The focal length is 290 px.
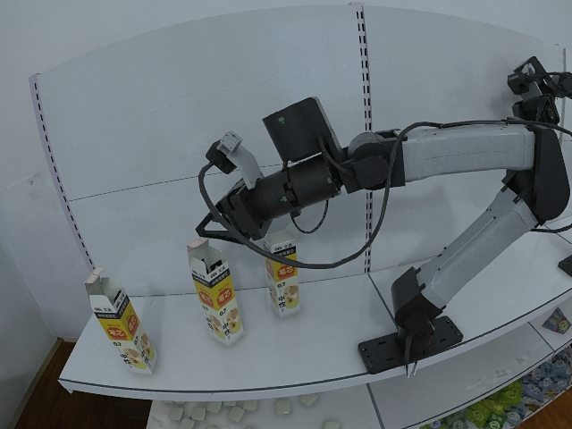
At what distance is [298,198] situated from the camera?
1.163ft

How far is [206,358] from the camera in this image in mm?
488

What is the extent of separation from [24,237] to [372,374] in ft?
3.75

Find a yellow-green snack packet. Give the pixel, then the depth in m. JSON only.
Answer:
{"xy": [478, 409], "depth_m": 0.916}

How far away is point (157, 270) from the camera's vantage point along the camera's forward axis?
0.64 meters

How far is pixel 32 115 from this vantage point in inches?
23.51

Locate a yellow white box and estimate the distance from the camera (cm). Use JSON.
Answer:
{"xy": [138, 346], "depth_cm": 42.1}

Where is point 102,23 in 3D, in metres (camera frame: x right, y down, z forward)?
(-0.468, -0.487, 0.531)

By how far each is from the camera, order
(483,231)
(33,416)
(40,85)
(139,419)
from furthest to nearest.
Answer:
1. (139,419)
2. (33,416)
3. (40,85)
4. (483,231)

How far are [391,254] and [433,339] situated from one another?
0.26 m

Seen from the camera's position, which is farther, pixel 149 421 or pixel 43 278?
pixel 43 278

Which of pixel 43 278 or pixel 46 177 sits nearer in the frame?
pixel 46 177

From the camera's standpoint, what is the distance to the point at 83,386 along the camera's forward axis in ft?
1.33

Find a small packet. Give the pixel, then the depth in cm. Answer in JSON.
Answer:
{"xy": [551, 323], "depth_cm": 74.7}

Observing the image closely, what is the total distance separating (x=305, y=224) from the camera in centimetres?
62.2

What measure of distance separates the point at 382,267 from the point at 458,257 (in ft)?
1.15

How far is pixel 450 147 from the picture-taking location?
0.965 feet

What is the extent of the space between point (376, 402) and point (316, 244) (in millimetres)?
526

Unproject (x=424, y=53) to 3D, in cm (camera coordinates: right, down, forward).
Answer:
(28.2, -32.8, 48.6)

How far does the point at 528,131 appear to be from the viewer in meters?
0.26
